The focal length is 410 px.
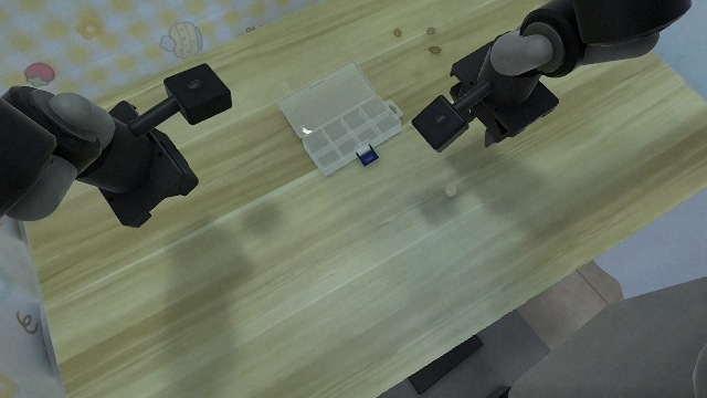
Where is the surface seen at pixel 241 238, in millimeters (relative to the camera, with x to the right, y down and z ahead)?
(-154, 54, 565)

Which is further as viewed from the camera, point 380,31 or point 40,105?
point 380,31

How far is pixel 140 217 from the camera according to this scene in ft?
1.13

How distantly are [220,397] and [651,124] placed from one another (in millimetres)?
713

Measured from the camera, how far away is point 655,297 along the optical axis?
1.106ft

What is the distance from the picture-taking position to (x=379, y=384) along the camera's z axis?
19.27 inches

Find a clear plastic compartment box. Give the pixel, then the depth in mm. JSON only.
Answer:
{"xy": [330, 107], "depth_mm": 623}

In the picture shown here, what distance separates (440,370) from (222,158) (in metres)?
0.72

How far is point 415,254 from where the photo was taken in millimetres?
550

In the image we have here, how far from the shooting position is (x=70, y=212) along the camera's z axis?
0.58 metres

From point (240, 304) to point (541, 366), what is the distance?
35.4cm

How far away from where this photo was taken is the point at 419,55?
682 millimetres

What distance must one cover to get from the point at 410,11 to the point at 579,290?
100.0cm

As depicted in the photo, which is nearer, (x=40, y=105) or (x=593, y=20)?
(x=40, y=105)

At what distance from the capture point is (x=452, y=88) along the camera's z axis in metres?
0.47

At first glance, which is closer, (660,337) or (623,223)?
(660,337)

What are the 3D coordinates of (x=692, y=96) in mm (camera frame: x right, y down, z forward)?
(527, -159, 639)

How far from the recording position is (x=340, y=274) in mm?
542
